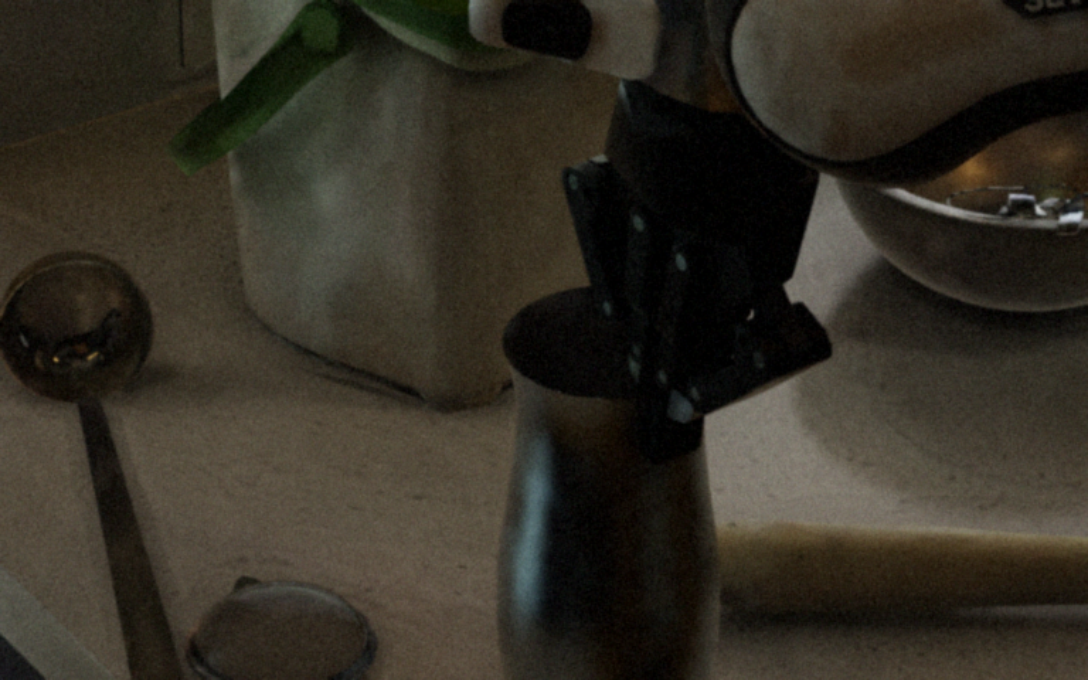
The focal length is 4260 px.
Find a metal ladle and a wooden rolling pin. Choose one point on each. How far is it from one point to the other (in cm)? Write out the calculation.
Metal ladle: at (54, 327), depth ≈ 188.1 cm
Wooden rolling pin: at (888, 558), depth ≈ 172.0 cm
Offset in the image plane ≈ 36.8 cm
Depth offset = 188.1 - 172.0 = 16.1 cm
Distance = √(offset in the image plane² + depth offset²) = √(36.8² + 16.1²) = 40.2 cm
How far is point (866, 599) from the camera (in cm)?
172.4
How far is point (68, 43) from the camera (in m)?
2.056
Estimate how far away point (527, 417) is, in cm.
155.8
